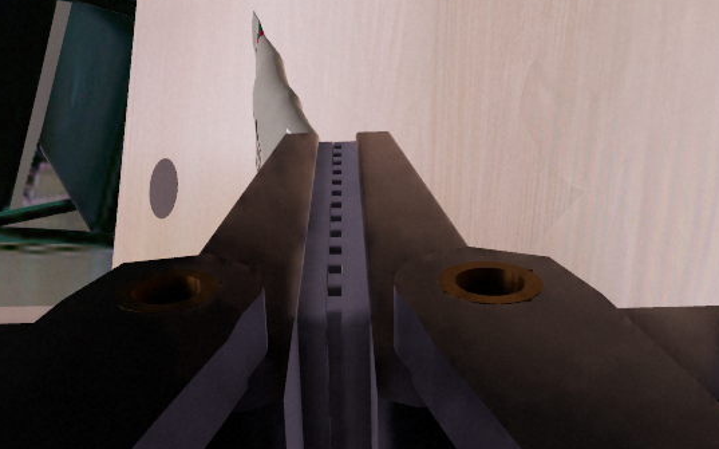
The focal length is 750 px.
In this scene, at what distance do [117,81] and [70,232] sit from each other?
282mm

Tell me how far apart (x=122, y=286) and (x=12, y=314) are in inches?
11.24

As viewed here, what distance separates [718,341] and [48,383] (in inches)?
1.48

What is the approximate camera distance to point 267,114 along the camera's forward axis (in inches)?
5.09

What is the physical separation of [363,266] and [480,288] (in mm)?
16

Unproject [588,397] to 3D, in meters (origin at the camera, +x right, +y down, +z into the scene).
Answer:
(0.010, 0.007, 0.032)

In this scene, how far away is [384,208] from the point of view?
7.1 centimetres

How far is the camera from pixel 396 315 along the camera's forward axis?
42 mm

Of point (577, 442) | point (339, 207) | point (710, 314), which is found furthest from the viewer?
point (339, 207)

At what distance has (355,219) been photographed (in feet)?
0.232

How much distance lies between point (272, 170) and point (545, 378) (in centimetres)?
5.5

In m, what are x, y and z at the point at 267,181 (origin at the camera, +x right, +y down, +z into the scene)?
(-0.010, -0.005, 0.080)

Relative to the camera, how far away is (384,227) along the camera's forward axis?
66 mm

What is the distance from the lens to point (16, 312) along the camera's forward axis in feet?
0.985

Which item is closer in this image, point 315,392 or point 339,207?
point 315,392

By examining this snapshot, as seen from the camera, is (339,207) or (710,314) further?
(339,207)

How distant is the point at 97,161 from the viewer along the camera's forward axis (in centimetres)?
136.3

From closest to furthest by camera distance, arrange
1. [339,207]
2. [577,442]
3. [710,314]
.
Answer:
[577,442]
[710,314]
[339,207]

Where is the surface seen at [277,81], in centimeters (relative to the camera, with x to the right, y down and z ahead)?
(-1.4, -2.5, 13.1)

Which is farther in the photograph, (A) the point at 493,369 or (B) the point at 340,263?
(B) the point at 340,263

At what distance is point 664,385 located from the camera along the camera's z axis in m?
0.032

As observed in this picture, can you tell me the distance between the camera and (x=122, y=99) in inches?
52.30
